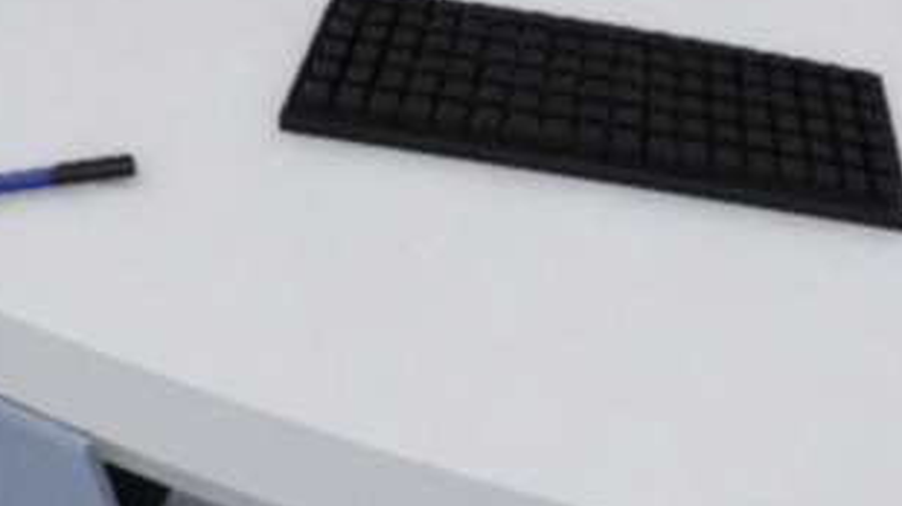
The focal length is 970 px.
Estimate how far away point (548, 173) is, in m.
0.52
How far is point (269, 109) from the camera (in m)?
0.54
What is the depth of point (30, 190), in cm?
48.2
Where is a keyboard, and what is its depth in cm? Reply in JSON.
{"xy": [516, 59], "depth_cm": 56.7}
